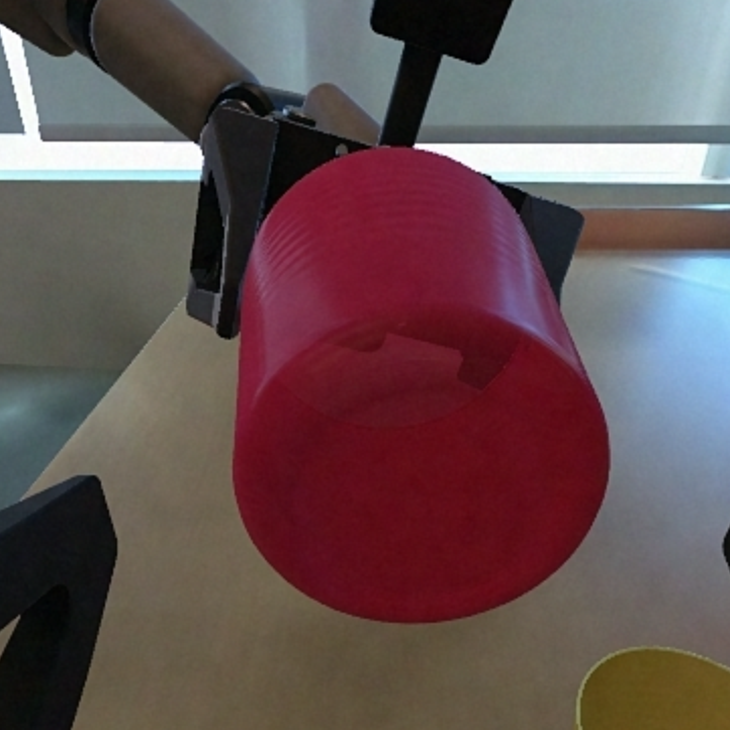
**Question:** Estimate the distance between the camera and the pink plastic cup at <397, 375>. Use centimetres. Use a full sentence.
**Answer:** From the lens, the pink plastic cup at <397, 375> is about 7.5 cm away.

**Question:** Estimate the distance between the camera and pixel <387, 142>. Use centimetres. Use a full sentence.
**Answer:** From the lens, pixel <387, 142> is about 23.3 cm away.

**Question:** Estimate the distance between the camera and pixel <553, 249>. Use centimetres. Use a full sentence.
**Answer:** From the lens, pixel <553, 249> is about 18.1 cm away.

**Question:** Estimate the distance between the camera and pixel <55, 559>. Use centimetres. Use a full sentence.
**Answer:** From the lens, pixel <55, 559> is about 6.6 cm away.

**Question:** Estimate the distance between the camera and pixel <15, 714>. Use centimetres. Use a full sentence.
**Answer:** From the lens, pixel <15, 714> is about 6.1 cm away.

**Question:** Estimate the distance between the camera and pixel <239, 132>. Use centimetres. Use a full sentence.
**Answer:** From the lens, pixel <239, 132> is about 17.8 cm away.

